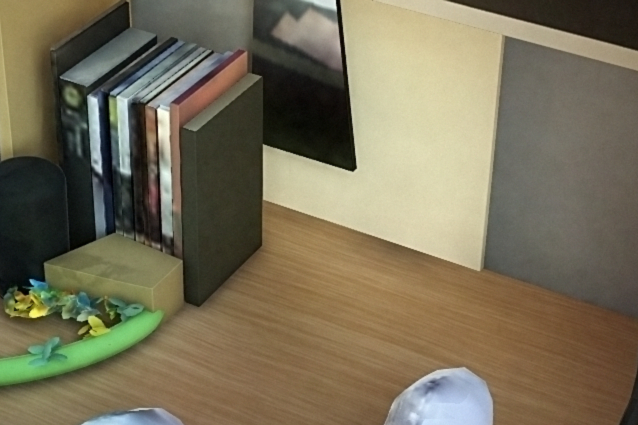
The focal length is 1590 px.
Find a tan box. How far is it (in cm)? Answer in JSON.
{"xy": [126, 265], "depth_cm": 187.5}
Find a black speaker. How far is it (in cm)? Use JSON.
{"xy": [38, 192], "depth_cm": 183.5}
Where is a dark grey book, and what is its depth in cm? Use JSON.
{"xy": [217, 141], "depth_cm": 182.9}
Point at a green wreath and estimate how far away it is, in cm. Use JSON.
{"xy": [133, 325], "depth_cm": 183.9}
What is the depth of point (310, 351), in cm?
184.8
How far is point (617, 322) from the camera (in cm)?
189.5
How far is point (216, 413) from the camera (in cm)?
175.8
